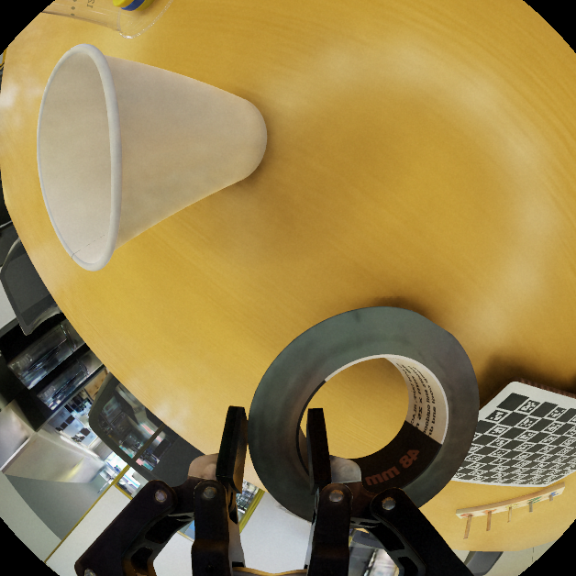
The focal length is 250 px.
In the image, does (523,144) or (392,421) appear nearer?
(523,144)

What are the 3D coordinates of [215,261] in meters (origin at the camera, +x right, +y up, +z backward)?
(-0.059, 0.021, -0.199)

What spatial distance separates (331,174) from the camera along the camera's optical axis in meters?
0.131

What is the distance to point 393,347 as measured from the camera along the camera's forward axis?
109 millimetres

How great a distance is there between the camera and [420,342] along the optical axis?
10.9 cm

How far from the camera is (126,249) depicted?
0.251 m

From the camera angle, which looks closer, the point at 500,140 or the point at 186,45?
the point at 500,140

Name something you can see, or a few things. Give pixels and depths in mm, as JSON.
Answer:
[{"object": "wooden number board", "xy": [466, 514], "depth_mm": 252}, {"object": "black tape roll", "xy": [434, 414], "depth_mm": 112}, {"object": "white cup", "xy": [144, 171], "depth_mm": 60}]

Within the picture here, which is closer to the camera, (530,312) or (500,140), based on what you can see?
(500,140)

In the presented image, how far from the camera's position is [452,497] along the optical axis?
251mm

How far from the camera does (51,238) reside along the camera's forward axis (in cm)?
38.4

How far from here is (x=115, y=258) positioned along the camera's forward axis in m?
0.272

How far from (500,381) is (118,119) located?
0.256 metres

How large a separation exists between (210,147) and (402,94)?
3.87 inches

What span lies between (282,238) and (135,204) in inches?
4.26

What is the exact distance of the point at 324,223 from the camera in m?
0.147

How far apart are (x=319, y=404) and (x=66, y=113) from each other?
29.4cm

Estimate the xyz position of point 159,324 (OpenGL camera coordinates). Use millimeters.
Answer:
(-163, -46, -293)
